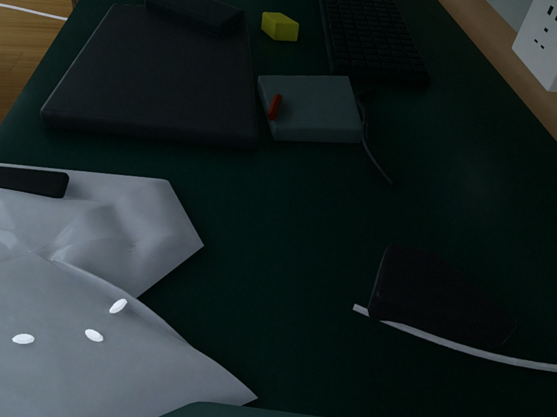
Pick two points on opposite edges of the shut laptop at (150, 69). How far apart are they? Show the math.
Physical size ≈ 21.0 cm
Edges: (73, 61), (252, 80)
Size in the image = √((252 - 73)² + (80 - 61)²) = 180 px
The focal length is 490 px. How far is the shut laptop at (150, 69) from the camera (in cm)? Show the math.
Depth = focal length · physical size / size in the image = 490 · 21.0 / 180 = 57.2 cm
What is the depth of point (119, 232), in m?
0.36
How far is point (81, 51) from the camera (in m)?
0.59
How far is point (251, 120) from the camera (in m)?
0.50
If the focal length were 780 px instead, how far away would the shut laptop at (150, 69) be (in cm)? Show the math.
Depth = focal length · physical size / size in the image = 780 · 21.0 / 180 = 91.0 cm
